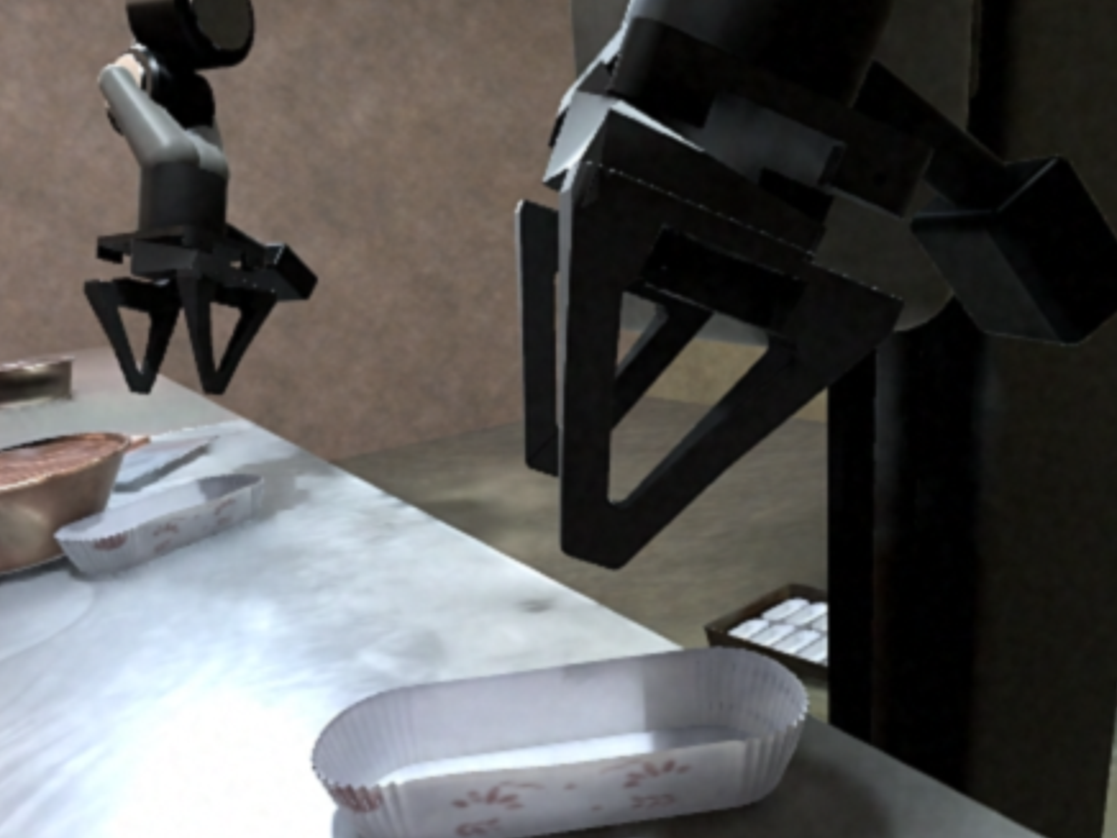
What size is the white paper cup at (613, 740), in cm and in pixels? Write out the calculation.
Real size ~ 15.3 cm
Endpoints: (320, 782), (806, 713)
Size in pixels = sqrt((806 - 320)**2 + (782 - 713)**2) = 491 px
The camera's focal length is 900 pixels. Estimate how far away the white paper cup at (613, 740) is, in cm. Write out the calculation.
Distance = focal length * real size / size in pixels = 900 * 15.3 / 491 = 28.0 cm
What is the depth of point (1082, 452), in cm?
41.3
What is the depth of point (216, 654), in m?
0.42
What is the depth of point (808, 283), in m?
0.17
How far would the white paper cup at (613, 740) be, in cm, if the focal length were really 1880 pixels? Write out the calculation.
Distance = focal length * real size / size in pixels = 1880 * 15.3 / 491 = 58.6 cm
